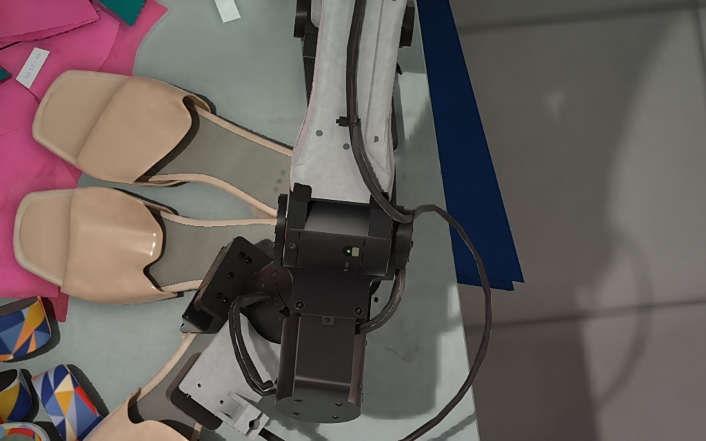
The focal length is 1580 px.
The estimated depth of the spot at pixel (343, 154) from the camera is 3.1 ft.
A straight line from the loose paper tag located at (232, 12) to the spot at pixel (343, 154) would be 1.3 ft long.
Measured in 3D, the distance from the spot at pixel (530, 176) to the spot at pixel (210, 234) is 3.0 ft.
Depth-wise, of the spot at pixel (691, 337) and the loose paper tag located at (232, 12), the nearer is the loose paper tag located at (232, 12).
